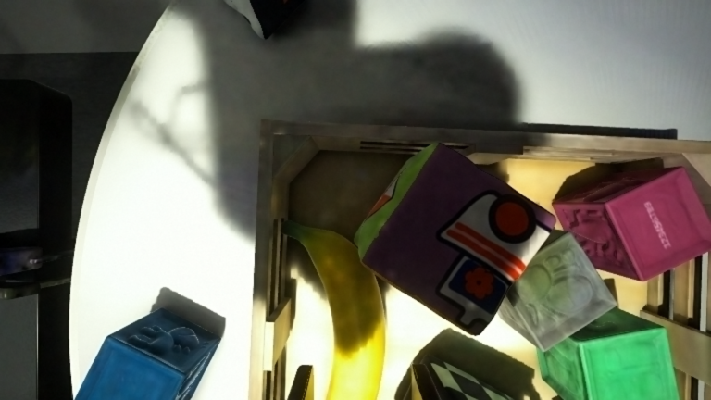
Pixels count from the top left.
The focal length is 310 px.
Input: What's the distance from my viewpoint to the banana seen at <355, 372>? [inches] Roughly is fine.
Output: The depth is 8in.
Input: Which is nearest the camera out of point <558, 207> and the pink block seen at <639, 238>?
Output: The pink block seen at <639, 238> is closer.
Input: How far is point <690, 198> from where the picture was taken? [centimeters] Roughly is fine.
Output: It's 19cm away.
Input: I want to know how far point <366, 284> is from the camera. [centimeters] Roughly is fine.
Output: Depth: 20cm.
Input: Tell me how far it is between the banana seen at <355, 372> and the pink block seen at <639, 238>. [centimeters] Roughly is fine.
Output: 20cm
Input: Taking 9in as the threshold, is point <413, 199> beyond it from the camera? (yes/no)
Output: no
